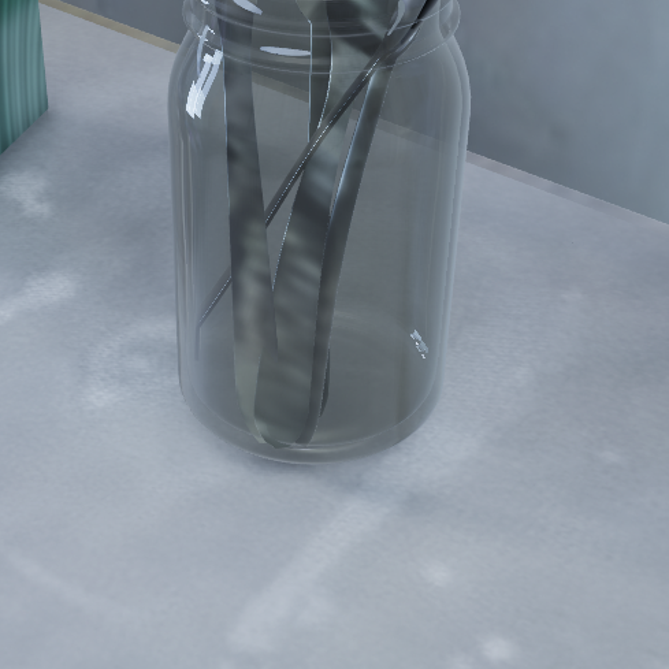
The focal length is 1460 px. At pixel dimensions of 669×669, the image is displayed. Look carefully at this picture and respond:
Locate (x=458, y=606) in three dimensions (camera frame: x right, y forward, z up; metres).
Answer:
(0.031, 0.371, -0.069)

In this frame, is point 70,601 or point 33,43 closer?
point 70,601

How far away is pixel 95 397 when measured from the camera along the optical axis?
435mm

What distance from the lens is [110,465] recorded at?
1.344 feet

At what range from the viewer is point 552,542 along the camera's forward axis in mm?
391

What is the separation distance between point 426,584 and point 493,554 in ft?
0.071

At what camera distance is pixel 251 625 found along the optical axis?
36.2 cm

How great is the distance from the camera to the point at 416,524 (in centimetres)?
39.5

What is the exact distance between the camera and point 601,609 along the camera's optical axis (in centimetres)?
37.2

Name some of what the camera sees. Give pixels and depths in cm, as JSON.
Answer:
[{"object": "clear glass cutlery jar", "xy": [350, 194], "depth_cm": 35.7}]

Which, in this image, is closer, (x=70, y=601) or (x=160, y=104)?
(x=70, y=601)

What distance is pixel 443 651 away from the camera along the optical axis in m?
0.358

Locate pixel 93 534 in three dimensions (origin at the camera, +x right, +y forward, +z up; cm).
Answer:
(-6.4, 38.7, -5.3)

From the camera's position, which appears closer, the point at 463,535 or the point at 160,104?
the point at 463,535

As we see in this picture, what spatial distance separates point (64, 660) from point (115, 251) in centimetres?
18.5

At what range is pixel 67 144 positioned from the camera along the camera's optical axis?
561mm

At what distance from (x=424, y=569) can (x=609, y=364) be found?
0.361 ft
